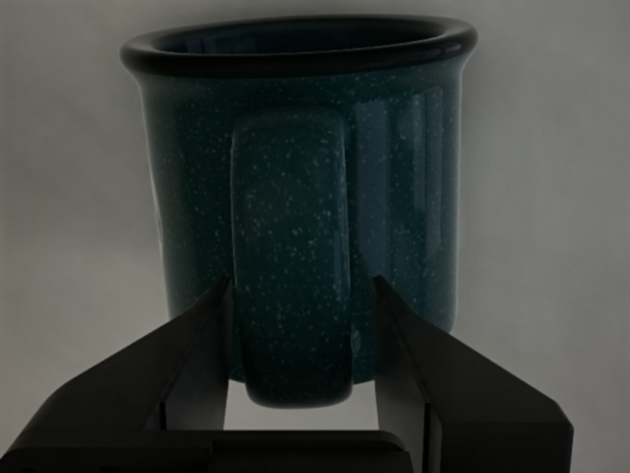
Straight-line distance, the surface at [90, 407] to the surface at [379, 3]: 8 inches.
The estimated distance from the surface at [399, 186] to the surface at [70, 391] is 4 inches.
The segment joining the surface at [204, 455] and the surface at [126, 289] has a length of 8 inches.
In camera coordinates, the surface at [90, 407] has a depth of 5 inches.
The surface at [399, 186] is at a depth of 8 inches.
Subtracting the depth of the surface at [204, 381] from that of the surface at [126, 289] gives 6 inches.
